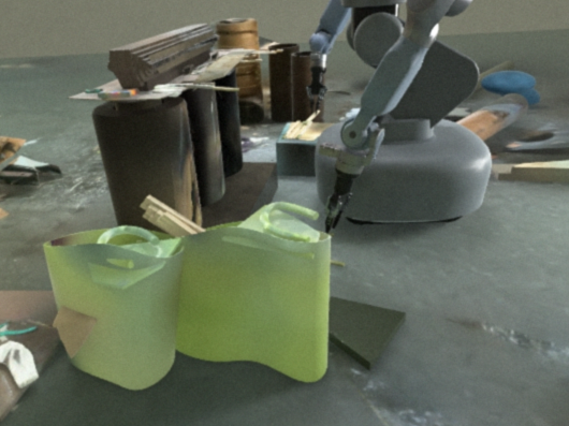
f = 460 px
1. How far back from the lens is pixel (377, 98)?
1155 millimetres
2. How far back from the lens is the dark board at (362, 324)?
1121 millimetres
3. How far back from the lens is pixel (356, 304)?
1192 millimetres
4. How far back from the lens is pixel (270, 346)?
1002 millimetres
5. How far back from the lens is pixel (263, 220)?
913 millimetres
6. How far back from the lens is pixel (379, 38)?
1404 millimetres
